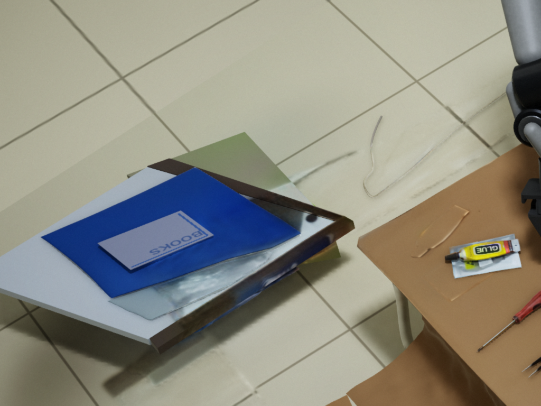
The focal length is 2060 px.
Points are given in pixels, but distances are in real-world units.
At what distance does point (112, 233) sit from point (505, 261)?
0.721 m

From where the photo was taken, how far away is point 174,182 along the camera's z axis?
3475 mm

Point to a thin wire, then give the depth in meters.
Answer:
(378, 194), 3.533 meters

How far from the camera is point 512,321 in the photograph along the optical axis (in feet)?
9.676

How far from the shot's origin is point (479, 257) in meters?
3.039

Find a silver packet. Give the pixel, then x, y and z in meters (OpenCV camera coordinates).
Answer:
(512, 258), at (0.356, 0.081, 3.035)

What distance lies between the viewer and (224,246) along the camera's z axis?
3340 mm

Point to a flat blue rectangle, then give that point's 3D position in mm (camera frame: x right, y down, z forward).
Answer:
(195,214), at (-123, 19, 3400)

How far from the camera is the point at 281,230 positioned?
3347 millimetres

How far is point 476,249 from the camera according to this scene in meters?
3.049

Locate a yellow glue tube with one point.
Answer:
[473, 254]

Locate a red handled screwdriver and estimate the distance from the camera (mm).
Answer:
(537, 299), 2956 mm

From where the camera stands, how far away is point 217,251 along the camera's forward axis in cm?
333.7

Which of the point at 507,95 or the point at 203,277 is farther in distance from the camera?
the point at 203,277

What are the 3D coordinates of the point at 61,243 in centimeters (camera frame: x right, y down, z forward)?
(-34.9, 6.7, 344.1)

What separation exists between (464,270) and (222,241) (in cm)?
47.6

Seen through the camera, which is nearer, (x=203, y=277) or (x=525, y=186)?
(x=525, y=186)

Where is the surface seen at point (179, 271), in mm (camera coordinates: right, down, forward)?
(-146, 111, 3331)

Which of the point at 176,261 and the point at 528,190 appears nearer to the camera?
the point at 528,190

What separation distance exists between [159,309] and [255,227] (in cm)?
21.2

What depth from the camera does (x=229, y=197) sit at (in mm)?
3424

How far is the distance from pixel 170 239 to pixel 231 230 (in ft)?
0.332
